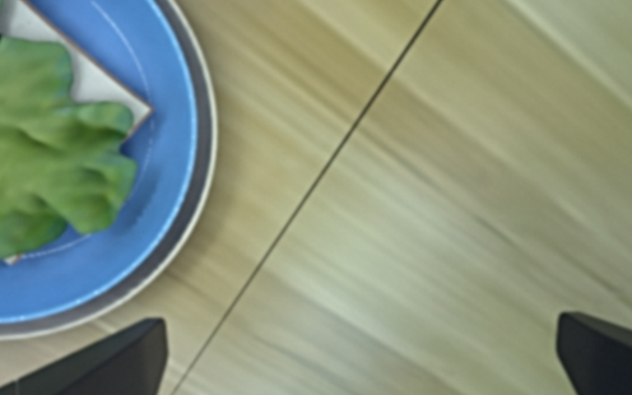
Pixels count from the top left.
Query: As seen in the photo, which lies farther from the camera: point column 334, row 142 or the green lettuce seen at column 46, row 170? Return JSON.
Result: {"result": "point column 334, row 142"}
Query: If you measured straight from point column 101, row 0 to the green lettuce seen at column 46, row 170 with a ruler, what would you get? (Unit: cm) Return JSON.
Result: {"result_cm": 8.9}
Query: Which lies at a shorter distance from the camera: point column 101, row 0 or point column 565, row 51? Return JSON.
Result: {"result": "point column 101, row 0"}
